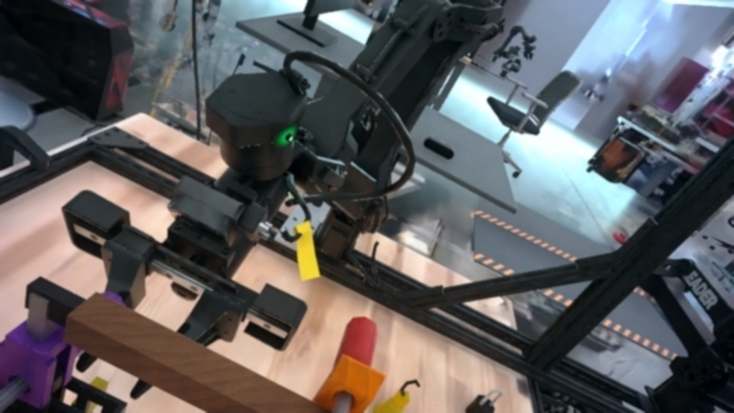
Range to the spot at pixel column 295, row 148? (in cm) The spot at pixel column 295, row 148 sits about 36.7 centimeters away.
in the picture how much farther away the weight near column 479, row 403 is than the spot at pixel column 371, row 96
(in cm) 29.1 centimeters, approximately.
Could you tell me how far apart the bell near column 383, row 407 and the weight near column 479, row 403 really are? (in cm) Around 13.5 centimeters, point to point.
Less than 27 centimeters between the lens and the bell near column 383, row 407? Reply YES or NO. NO.
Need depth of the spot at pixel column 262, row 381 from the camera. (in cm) 16.3 centimeters, roughly.
